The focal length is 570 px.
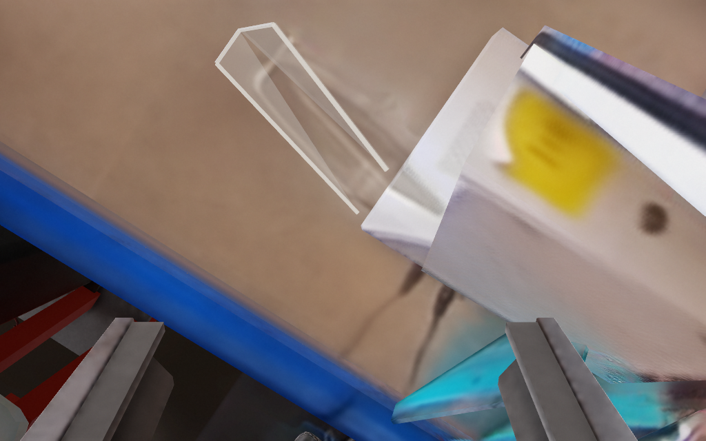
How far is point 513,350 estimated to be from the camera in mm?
131

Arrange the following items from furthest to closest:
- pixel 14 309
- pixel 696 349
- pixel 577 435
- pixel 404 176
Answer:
pixel 14 309, pixel 404 176, pixel 696 349, pixel 577 435

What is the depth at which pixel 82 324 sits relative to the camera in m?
1.128

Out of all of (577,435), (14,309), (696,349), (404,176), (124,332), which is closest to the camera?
(577,435)

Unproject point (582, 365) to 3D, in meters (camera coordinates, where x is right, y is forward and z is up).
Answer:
(0.049, 0.122, -0.031)

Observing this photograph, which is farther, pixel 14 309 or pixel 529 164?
pixel 14 309

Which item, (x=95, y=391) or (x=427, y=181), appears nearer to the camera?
(x=95, y=391)

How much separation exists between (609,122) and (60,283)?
97.0 cm

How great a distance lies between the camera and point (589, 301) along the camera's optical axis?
0.875 feet

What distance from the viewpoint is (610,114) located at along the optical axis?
6.30 inches

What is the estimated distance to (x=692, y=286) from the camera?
0.227 metres

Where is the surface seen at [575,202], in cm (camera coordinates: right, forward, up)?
(8.6, 22.2, 0.7)

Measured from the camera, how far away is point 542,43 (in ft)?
0.846

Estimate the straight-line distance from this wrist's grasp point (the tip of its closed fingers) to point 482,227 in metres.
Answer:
0.123

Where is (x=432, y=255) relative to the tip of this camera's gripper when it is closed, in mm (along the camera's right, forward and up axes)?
(49, 168, 6)

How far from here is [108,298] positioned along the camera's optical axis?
3.685 ft

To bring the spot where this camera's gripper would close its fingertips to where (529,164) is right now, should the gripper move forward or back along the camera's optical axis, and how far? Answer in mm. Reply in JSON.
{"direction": "forward", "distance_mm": 63}

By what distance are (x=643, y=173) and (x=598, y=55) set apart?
56 mm

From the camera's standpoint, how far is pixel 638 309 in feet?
0.810

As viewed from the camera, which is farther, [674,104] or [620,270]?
[620,270]

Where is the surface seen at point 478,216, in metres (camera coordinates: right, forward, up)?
(0.055, 0.252, 0.002)

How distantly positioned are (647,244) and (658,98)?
9.9cm

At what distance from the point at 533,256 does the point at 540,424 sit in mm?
144

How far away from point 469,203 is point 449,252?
65mm

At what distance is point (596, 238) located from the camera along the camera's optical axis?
22.3 cm

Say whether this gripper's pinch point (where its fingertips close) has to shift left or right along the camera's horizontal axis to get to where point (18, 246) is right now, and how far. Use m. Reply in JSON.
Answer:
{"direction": "left", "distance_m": 0.422}

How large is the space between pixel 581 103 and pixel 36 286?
87.3 cm
